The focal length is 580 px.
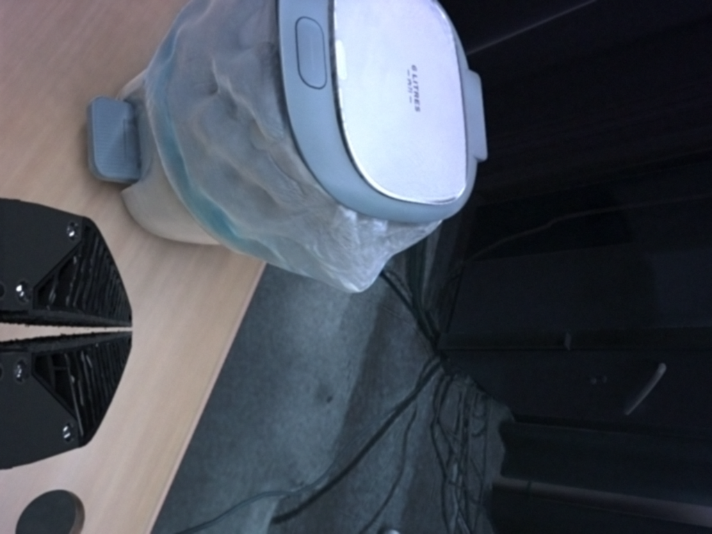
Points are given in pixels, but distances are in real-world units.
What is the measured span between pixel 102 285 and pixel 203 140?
241mm

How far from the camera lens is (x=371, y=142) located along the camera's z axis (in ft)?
1.222

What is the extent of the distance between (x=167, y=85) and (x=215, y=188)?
82 millimetres

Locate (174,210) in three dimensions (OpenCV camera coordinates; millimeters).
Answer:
(-146, -45, 466)

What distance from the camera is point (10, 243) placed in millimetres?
121

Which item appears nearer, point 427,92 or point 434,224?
point 427,92

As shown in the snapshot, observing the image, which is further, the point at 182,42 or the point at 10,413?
the point at 182,42

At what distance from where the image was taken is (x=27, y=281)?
4.94 inches

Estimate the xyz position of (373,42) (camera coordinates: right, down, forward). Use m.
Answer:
(0.011, -0.148, 0.383)

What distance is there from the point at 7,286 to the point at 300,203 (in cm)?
26.6

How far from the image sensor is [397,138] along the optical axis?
0.392 metres

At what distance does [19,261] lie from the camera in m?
0.123

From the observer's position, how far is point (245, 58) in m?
0.353

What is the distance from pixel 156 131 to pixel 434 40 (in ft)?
0.714

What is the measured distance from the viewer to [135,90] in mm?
480

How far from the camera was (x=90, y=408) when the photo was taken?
15.1cm

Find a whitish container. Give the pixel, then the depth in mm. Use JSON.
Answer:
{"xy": [341, 248], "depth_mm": 414}

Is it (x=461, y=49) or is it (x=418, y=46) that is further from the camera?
(x=461, y=49)
